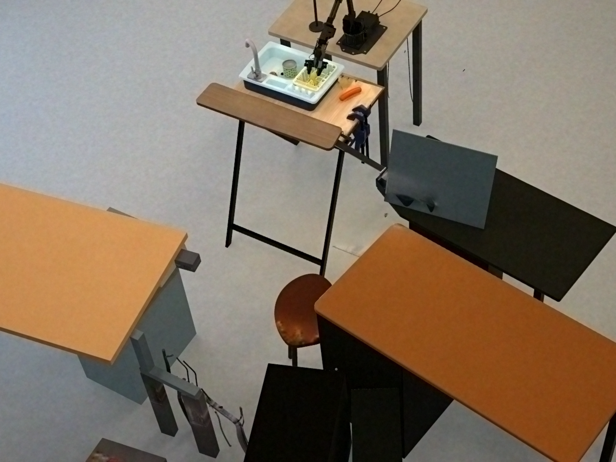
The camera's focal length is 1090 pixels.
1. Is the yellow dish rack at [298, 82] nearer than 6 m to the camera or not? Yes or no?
Yes
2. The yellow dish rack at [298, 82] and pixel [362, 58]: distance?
~0.38 m
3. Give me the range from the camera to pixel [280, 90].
~4.65 m
